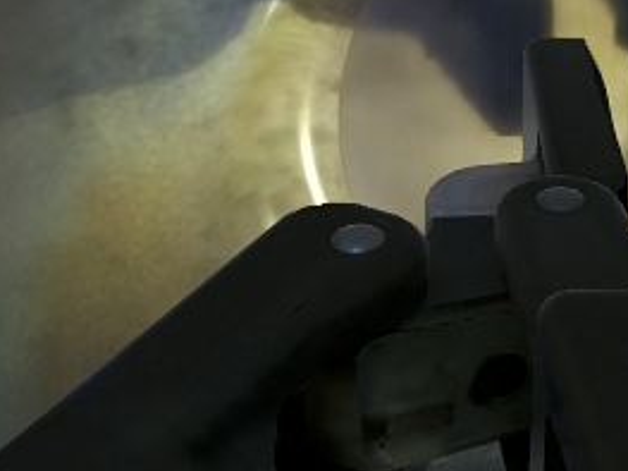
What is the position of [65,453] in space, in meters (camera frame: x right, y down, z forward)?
(-0.017, 0.015, 0.097)

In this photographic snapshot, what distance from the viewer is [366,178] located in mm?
182

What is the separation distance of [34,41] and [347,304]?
0.176ft

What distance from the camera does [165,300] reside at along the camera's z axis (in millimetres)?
176

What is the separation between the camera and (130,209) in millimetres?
169

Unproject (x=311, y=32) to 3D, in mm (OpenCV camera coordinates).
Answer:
(0, -25, 171)

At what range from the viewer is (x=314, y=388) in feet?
0.407

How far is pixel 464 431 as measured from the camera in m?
0.126

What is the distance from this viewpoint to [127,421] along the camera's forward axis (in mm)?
100

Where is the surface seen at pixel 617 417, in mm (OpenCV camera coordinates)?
(19, 12, 89)

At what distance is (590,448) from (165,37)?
88mm

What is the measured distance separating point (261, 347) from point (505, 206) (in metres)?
0.029

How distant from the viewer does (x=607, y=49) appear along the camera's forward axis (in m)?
0.171

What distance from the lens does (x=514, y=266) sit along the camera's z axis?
116 mm

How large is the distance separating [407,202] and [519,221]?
64 millimetres

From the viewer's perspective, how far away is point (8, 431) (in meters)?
0.162
